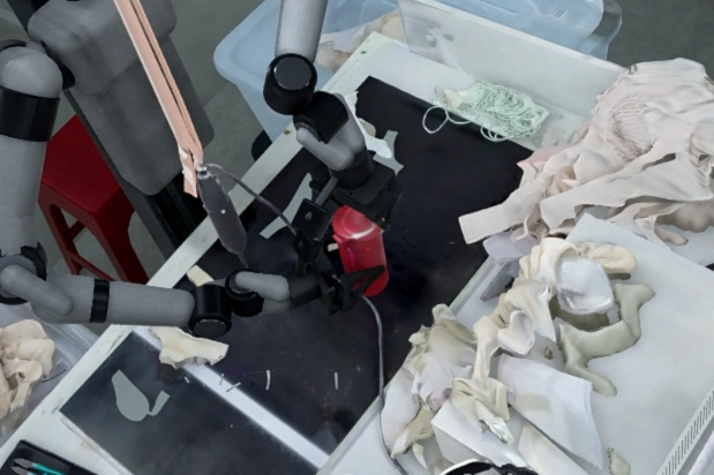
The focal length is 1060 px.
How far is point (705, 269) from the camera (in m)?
1.436
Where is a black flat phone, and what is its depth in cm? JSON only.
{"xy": [50, 458], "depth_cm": 161.7}
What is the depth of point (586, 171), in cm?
161.8
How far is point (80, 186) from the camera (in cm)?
236.3
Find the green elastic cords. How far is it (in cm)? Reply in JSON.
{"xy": [525, 120], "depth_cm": 179.9}
